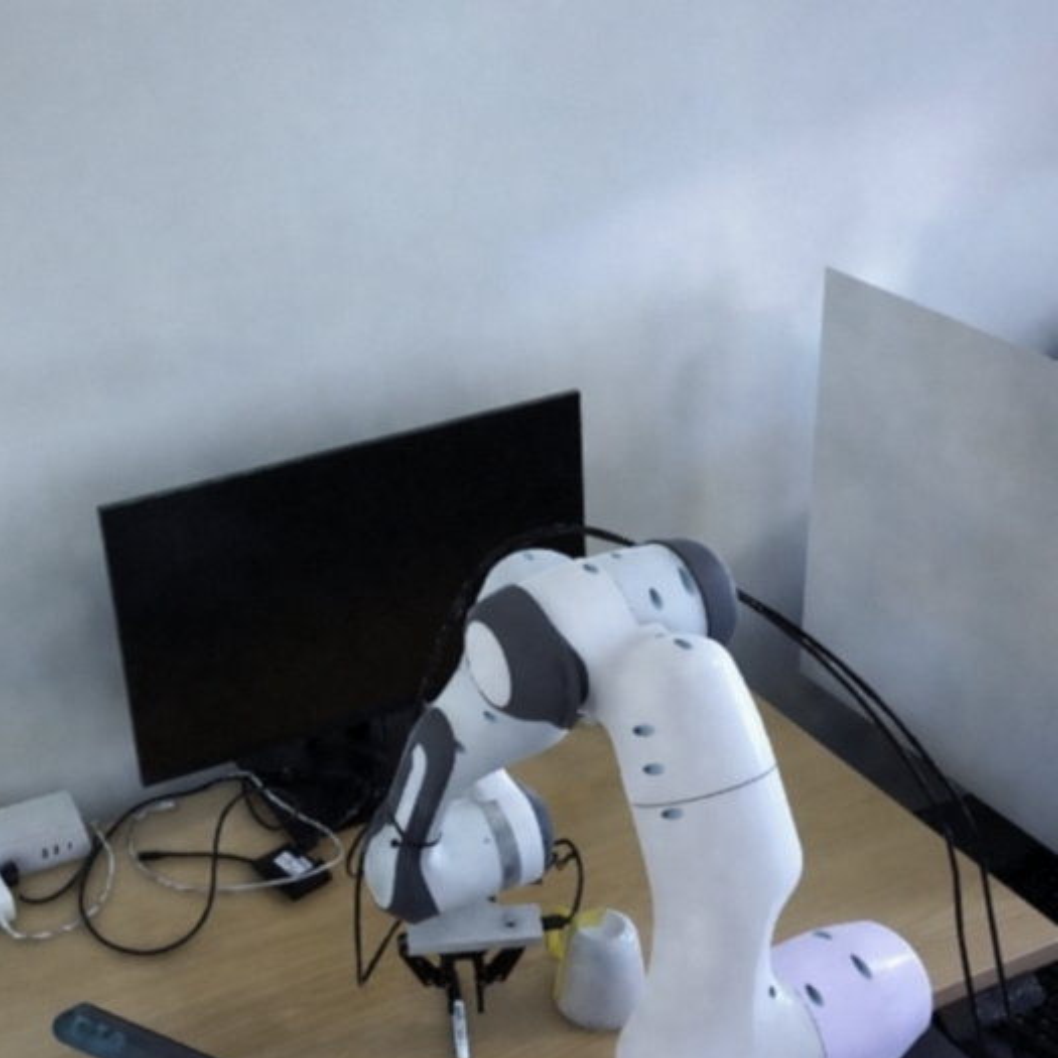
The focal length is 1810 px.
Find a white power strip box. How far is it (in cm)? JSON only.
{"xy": [35, 843], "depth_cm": 225.0}
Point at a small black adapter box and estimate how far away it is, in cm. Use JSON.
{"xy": [283, 865], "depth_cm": 219.9}
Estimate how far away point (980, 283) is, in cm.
265.3
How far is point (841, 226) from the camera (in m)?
2.504
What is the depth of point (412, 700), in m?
2.275
